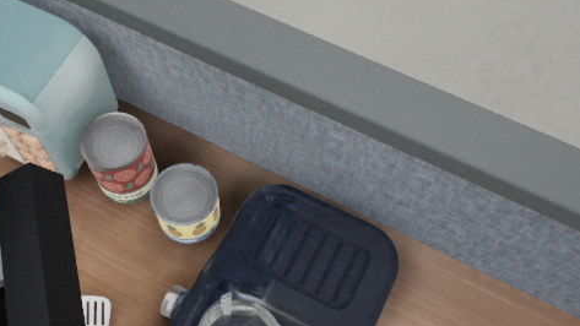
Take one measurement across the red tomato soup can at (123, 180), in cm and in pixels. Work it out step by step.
Physical span ≈ 6.0 cm
Opposite edges: (103, 192), (155, 163)
Span in pixels = √((155 - 103)² + (192 - 163)²) = 60 px
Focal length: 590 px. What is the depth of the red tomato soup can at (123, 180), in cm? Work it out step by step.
Depth = focal length × physical span / span in pixels = 590 × 6.0 / 60 = 59.0 cm
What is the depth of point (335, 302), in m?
0.525
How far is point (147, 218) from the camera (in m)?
0.599
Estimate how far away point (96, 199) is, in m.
0.607
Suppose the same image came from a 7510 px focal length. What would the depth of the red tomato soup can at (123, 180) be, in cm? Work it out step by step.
Depth = focal length × physical span / span in pixels = 7510 × 6.0 / 60 = 751.0 cm
